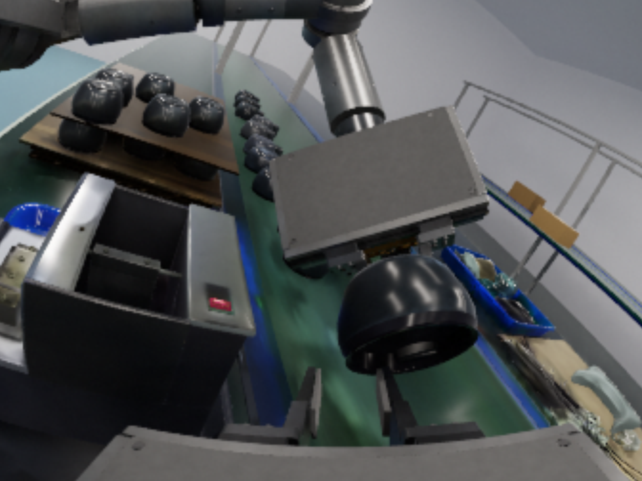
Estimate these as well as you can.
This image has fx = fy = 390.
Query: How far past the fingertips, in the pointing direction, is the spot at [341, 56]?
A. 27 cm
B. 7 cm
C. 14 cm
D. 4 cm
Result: C. 14 cm
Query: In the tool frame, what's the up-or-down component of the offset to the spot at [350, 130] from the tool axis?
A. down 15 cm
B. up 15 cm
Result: B. up 15 cm
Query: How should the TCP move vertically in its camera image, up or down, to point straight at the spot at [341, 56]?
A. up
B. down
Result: A. up
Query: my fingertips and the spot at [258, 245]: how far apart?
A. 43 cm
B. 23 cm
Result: A. 43 cm
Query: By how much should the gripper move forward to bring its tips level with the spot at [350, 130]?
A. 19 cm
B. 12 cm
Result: B. 12 cm
